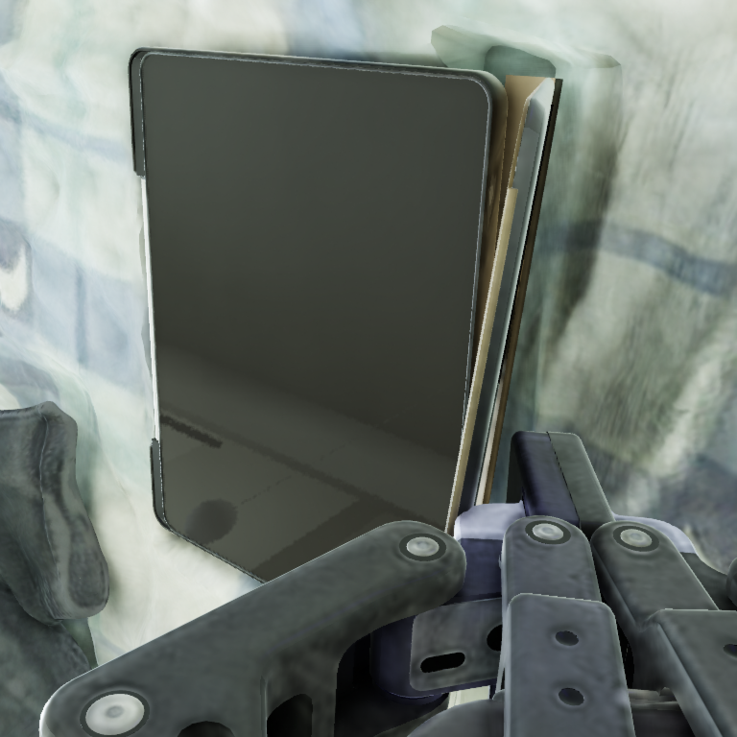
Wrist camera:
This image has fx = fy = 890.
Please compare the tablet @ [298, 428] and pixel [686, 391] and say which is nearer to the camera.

pixel [686, 391]

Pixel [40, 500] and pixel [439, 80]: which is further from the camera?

pixel [40, 500]

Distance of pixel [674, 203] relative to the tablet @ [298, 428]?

about 22.9 cm

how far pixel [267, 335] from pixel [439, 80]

about 16.2 cm

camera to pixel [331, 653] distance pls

about 10.5 cm

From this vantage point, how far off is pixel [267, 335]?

about 45.4 cm

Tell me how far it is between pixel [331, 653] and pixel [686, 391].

about 21.7 cm

